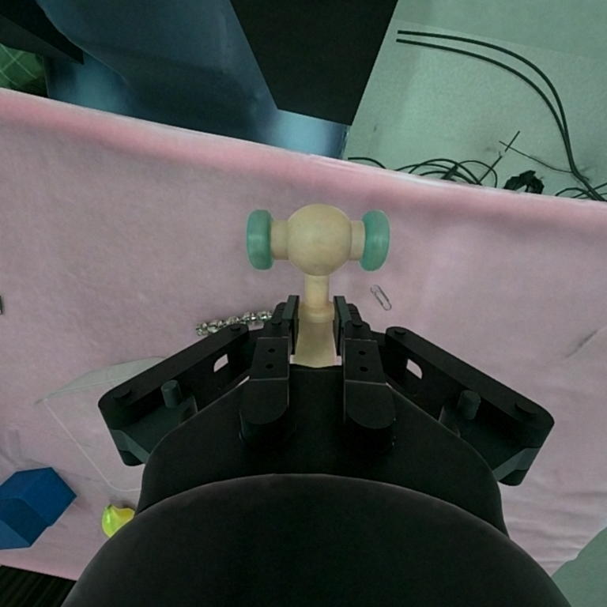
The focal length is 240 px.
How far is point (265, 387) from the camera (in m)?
0.07
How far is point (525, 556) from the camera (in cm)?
2.8
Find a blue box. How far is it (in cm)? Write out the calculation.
Location: (39, 507)
Edges: (2, 483), (45, 529)
Span in pixels = sqrt((45 - 2)^2 + (529 - 483)^2) = 63 px
Physical span: about 8.9 cm
Depth = focal length * physical span / span in pixels = 240 * 8.9 / 63 = 33.9 cm
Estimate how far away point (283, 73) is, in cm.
31.5
